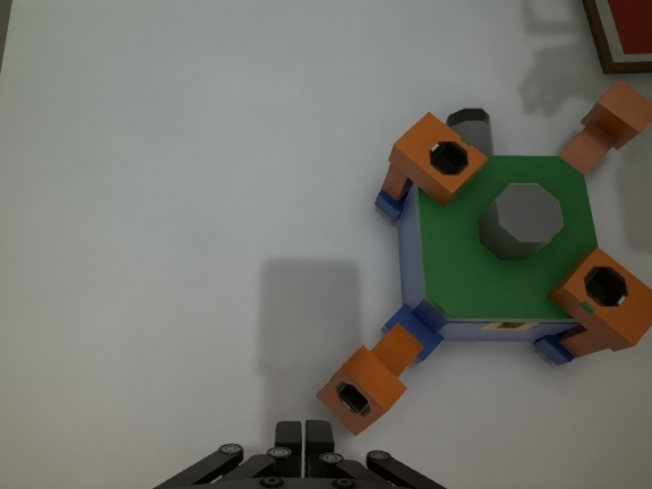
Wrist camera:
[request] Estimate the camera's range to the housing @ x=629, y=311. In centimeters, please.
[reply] 19.9 cm
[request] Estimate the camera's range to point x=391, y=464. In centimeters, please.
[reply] 13.9 cm
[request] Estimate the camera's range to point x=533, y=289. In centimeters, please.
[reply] 21.4 cm
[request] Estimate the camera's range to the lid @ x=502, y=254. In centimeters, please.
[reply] 21.3 cm
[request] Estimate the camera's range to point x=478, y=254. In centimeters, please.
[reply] 21.8 cm
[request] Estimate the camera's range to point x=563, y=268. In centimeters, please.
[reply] 21.8 cm
